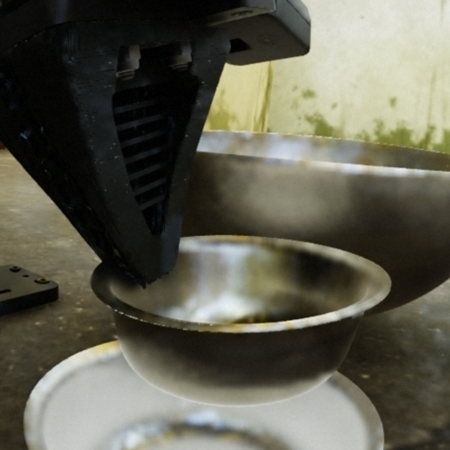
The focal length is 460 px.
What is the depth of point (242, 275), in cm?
15.6
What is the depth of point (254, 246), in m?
0.158
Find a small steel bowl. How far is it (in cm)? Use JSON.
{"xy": [263, 350], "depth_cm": 8.9}
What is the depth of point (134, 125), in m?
0.120
